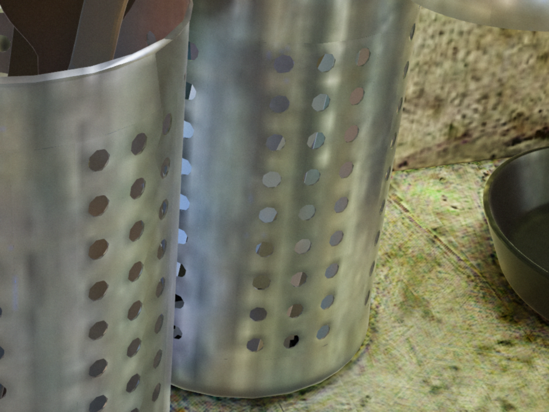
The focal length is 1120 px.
Of the surface at (x=507, y=154) and the surface at (x=17, y=362), which sits deeper in the scene? Reply in plain English. -> As for the surface at (x=507, y=154) and the surface at (x=17, y=362), the farther away is the surface at (x=507, y=154).
Between the surface at (x=390, y=314) and the surface at (x=328, y=163), what's closest to the camera? Reply in plain English. -> Checking the surface at (x=390, y=314) against the surface at (x=328, y=163), the one with less depth is the surface at (x=328, y=163).
What depth would a depth sensor at the camera report for the surface at (x=269, y=198)? Reply in plain English. -> Measured from the camera, the surface at (x=269, y=198) is 404 millimetres away.
Where along the depth axis is the surface at (x=395, y=285), counting from the camera? Reply in plain English. -> Along the camera's viewing axis, the surface at (x=395, y=285) is 535 millimetres out.
What's the z-distance of the surface at (x=178, y=350) from the camera? Reply in plain English. -> The distance from the camera to the surface at (x=178, y=350) is 445 millimetres.
What's the as-the-crow-flies distance from the surface at (x=507, y=154) to the surface at (x=178, y=350)? Reply in plain English. -> The actual distance between the surface at (x=507, y=154) and the surface at (x=178, y=350) is close to 281 millimetres.
Between the surface at (x=395, y=285) and the surface at (x=328, y=163), what's the distance? Reply in plain English. -> As the crow flies, the surface at (x=395, y=285) to the surface at (x=328, y=163) is 147 millimetres.
